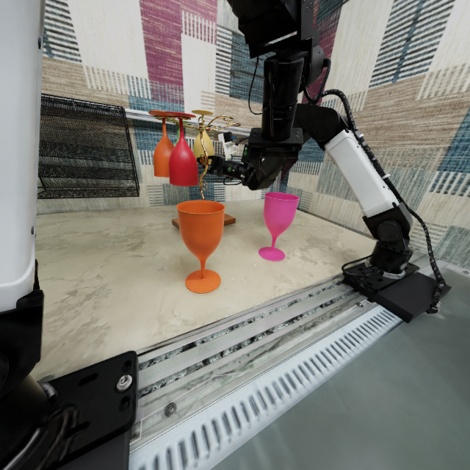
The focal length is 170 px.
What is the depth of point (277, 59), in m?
0.240
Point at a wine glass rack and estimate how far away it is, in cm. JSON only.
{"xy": [203, 174], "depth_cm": 57.9}
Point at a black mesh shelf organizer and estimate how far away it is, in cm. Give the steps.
Position in the image: (40, 175)
Edges: (88, 100), (88, 198)
Size in pixels = 198 - 100 = 98 px
True size ~ 33.2 cm
Distance = focal length * true size / size in pixels = 170 * 33.2 / 98 = 57.6 cm
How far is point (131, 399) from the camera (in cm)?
16.6
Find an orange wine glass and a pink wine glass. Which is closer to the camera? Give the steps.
Orange wine glass: pixel (196, 222), depth ~ 26.7 cm
Pink wine glass: pixel (283, 214), depth ~ 39.6 cm
Compare the depths: 26.7 < 39.6
Answer: orange wine glass
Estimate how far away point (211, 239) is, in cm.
28.9
